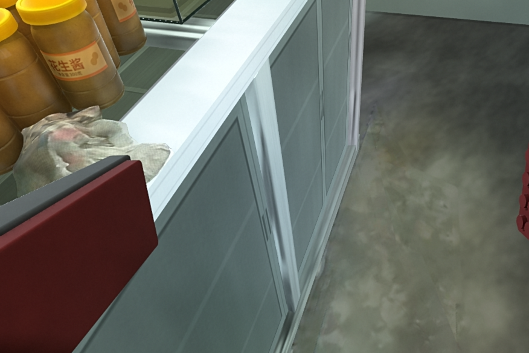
if the hand moves 20 in straight ahead, does it still fall short of the yellow capped jar at [67, 61]
Return JSON.

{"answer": false}

How far off is pixel [38, 159] from the hand's fingertips? Use inches. A rough figure will do. Return JSON.

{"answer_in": 14}

How far is it from the fingertips to pixel [39, 35]? Use inches. A rough figure will do. Return JSON.

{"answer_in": 16}

Could you tell me the side and height adjustment to line the gripper up with the yellow capped jar at [67, 61]? Use inches. A rough figure will do. Return JSON. Count right and down as positive.

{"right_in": -10, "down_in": -1}

lateral/vertical alignment correction for pixel [44, 35]
Use inches. A rough figure will do. Return JSON. Count right and down as positive.

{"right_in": -10, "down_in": -2}

i need the depth for pixel [44, 35]
Use inches. A rough figure will do. Return JSON.

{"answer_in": 15}

